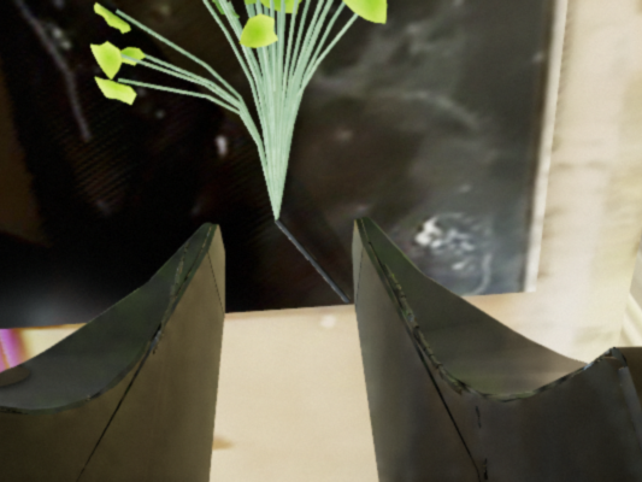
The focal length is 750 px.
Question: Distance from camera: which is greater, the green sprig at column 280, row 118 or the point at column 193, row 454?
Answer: the green sprig at column 280, row 118

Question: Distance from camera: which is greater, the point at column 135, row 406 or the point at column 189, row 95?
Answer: the point at column 189, row 95

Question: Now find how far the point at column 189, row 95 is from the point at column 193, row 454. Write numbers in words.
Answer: ninety millimetres

